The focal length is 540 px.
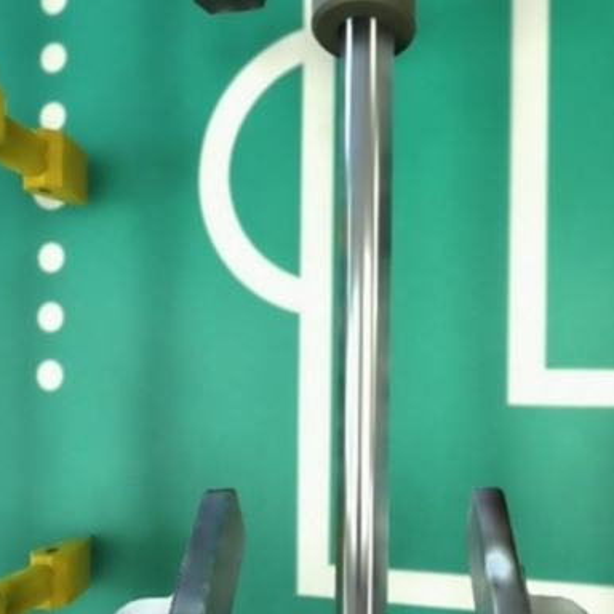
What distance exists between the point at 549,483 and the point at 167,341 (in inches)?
7.22

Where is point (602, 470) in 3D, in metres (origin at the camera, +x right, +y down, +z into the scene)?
(0.119, 0.066, 0.201)

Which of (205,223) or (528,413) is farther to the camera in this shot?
(205,223)

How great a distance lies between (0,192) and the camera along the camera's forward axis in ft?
1.002

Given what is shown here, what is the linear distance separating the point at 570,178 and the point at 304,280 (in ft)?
0.392

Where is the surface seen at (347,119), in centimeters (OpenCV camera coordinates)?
(1.3, -5.3, 16.6)

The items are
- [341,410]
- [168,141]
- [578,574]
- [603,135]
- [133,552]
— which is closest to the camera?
[341,410]

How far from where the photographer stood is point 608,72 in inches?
8.80

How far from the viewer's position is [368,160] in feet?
0.531

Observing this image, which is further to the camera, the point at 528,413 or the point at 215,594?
the point at 528,413

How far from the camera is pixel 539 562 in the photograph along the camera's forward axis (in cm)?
20.3

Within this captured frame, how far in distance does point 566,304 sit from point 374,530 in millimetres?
128

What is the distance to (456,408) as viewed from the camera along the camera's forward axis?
0.222 m

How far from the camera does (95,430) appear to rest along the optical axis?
0.272m

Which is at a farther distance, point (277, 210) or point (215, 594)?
point (277, 210)

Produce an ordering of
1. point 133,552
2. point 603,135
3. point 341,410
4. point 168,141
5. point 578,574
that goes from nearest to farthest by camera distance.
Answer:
point 341,410 → point 578,574 → point 603,135 → point 133,552 → point 168,141

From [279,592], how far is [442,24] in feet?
0.849

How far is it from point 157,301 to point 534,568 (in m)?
0.207

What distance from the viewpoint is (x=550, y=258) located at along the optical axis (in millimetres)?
220

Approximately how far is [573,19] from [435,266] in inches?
4.47

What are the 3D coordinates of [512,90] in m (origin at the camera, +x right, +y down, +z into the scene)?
(0.087, -0.089, 0.234)

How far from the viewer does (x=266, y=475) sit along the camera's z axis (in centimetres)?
24.3

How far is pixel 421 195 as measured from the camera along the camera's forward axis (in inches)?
9.44
